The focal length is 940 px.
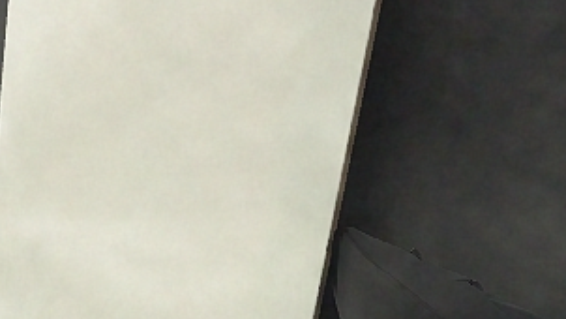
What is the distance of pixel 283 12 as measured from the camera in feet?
0.487

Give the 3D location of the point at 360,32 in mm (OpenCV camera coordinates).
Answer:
(12, -20, 148)

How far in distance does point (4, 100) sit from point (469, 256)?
0.092 metres

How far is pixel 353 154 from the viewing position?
0.183 m

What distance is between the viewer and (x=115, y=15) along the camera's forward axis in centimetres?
15.3

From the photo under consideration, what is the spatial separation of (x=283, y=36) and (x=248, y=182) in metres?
0.025

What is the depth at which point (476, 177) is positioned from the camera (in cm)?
18.1

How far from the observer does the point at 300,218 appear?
158 mm

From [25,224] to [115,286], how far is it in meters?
0.020

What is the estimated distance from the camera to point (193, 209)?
0.160 meters

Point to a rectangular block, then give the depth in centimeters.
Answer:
[147,316], 16.7 centimeters

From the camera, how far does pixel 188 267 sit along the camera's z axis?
0.163 metres

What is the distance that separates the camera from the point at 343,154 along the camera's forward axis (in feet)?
0.503

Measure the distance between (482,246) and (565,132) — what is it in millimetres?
26

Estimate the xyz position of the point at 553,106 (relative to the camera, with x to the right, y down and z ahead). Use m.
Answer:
(0.048, -0.010, 0.175)
